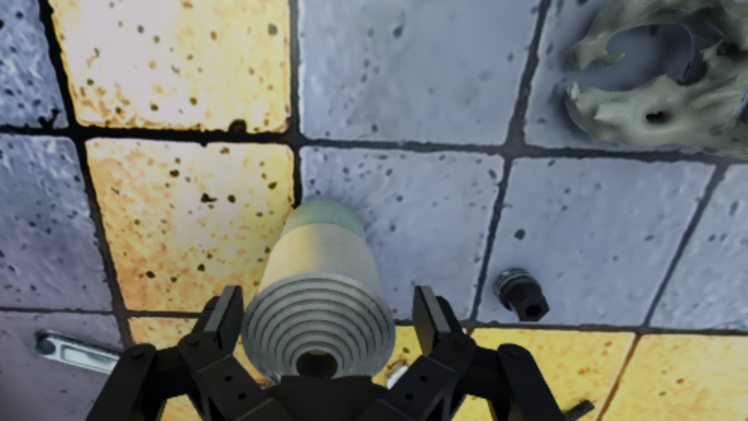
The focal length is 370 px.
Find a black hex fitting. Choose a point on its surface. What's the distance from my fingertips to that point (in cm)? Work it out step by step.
Where the fingertips would meet: at (328, 294), depth ≈ 19.1 cm
Black hex fitting: at (517, 287), depth ≈ 28.7 cm
Ahead = object depth - fingertip depth = 28.7 - 19.1 = 9.6 cm
Right of the fingertips ≈ 14.5 cm
Down from the fingertips ≈ 1.1 cm
Total distance = √(ahead² + right² + down²) = √(9.6² + 14.5² + 1.1²) = 17.4 cm
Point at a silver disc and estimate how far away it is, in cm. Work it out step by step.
Pixel: (272, 340)
Edge pixels: (240, 329), (393, 319)
Size in pixels = √((393 - 240)² + (329 - 319)²) = 153 px
Actual size ≈ 7.3 cm
Distance from the camera = focal length × actual size / size in pixels = 370 × 7.3 / 153 = 17.7 cm
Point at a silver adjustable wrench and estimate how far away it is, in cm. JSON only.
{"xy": [80, 351], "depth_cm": 33.1}
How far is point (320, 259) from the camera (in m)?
0.181
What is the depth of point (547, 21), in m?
0.231
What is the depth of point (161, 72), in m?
0.243
